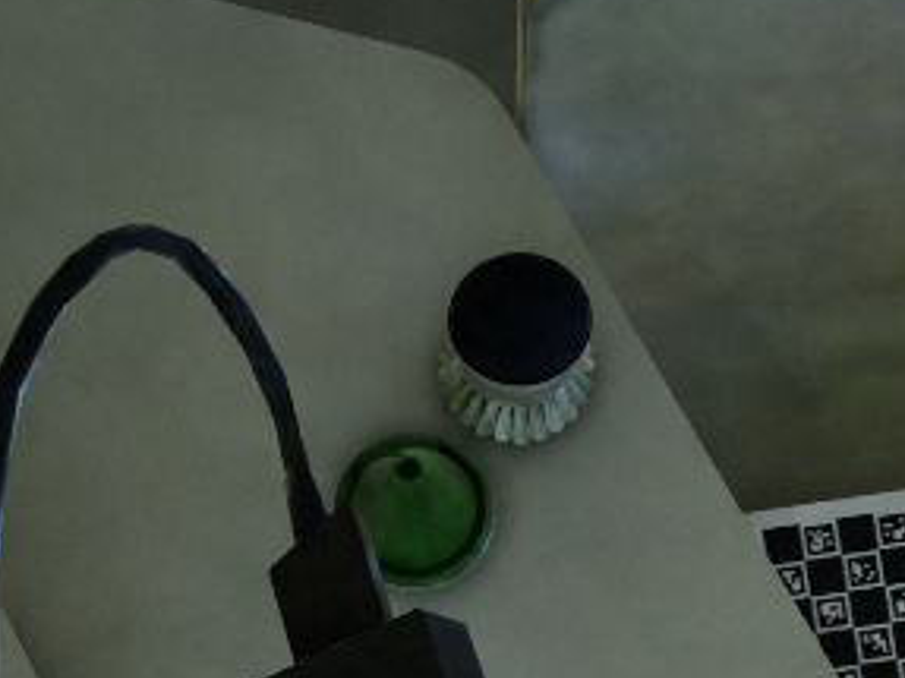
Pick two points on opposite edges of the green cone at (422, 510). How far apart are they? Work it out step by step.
True span: about 7.0 cm
Edges: (378, 440), (463, 573)
Span in the image = sqrt((463 - 378)^2 + (573 - 440)^2) = 158 px
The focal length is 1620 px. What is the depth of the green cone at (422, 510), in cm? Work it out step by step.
Distance from the camera = focal length * true span / span in the image = 1620 * 7.0 / 158 = 71.8 cm
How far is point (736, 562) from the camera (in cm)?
69.3
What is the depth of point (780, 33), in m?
0.78
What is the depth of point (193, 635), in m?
0.71
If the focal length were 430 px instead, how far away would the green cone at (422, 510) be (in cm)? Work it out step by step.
Distance from the camera = focal length * true span / span in the image = 430 * 7.0 / 158 = 19.1 cm
